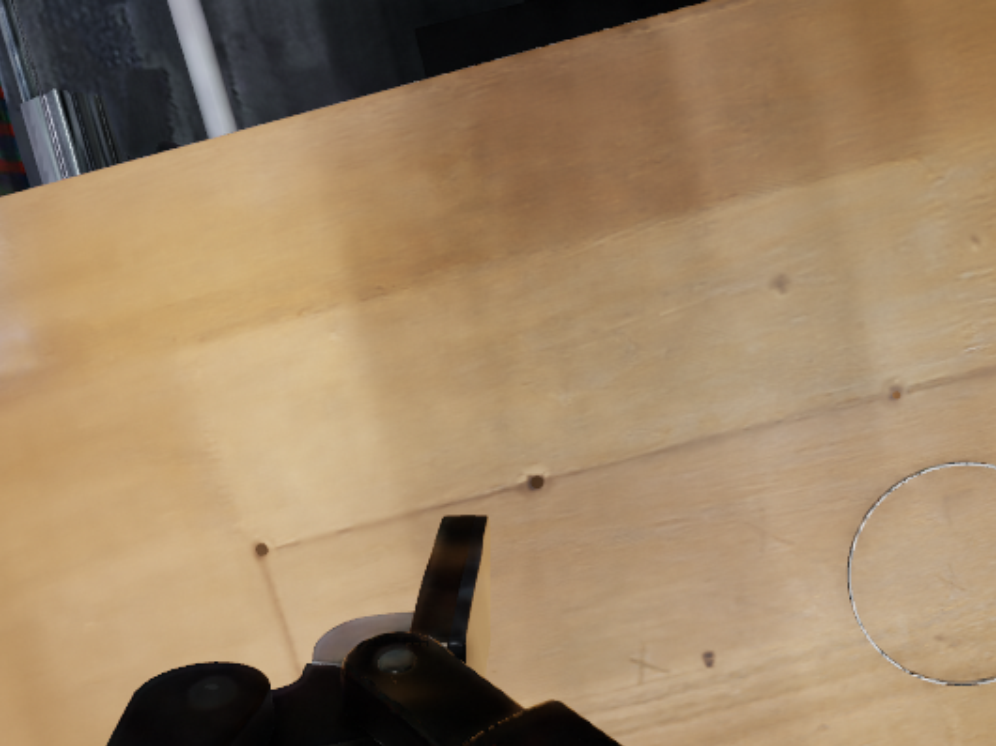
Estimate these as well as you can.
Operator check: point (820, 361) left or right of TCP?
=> right
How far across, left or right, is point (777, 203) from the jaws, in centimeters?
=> 4.1 cm right
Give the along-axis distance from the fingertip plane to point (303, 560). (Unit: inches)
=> approx. 6.7 in
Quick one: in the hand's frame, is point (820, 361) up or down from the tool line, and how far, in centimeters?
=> 1.5 cm down
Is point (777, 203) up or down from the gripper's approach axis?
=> up
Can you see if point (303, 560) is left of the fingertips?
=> yes
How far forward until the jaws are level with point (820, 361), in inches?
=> approx. 6.7 in
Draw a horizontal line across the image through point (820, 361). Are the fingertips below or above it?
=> below
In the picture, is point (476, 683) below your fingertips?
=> yes
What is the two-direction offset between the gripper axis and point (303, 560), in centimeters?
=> 12.5 cm left; 8.7 cm down
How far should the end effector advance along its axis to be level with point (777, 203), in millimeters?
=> approx. 181 mm
